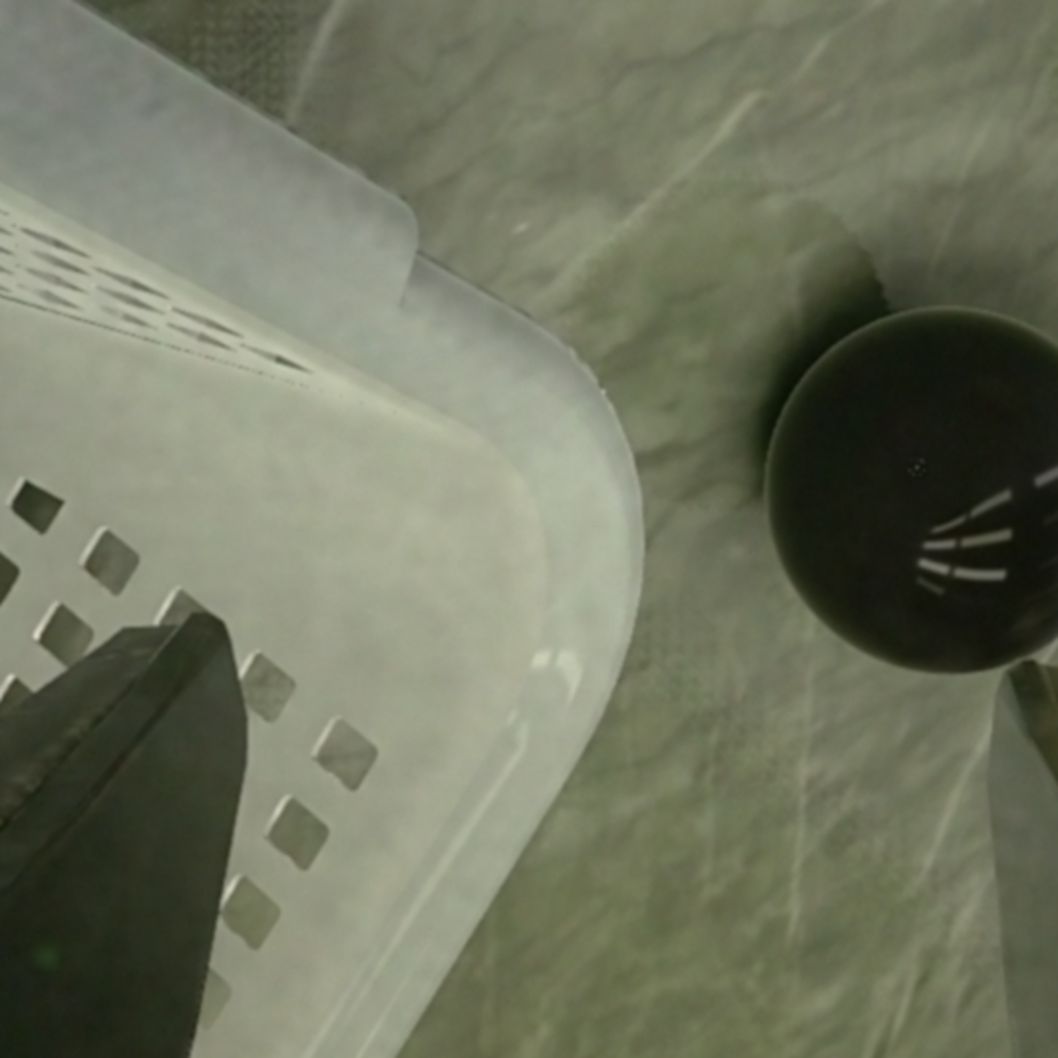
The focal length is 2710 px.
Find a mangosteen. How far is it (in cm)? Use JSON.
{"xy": [913, 444], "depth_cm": 43.7}
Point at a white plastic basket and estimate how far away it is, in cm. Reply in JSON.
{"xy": [297, 516], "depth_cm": 31.4}
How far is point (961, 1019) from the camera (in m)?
0.59
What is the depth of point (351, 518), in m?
0.31
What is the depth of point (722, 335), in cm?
45.6
